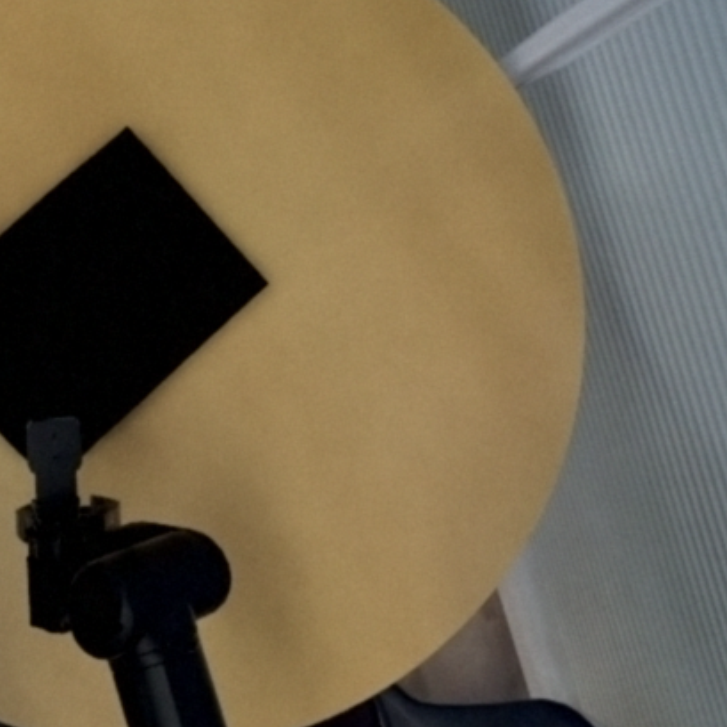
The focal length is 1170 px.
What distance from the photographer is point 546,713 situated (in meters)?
1.272

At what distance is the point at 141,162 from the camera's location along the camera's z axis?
1.337 meters

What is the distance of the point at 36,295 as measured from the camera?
51.33 inches

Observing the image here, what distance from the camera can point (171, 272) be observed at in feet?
4.424

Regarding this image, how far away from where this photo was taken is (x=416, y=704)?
1502mm

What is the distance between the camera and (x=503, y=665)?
2.233 m

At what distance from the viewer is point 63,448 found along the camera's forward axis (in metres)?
1.038

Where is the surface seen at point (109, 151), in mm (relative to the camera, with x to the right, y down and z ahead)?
(-295, -245, 1328)

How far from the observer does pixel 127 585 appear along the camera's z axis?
90.1 centimetres

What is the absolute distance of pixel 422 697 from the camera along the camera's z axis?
2.191 m

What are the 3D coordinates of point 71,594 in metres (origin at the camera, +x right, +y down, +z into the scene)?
(-0.229, 0.180, 0.917)
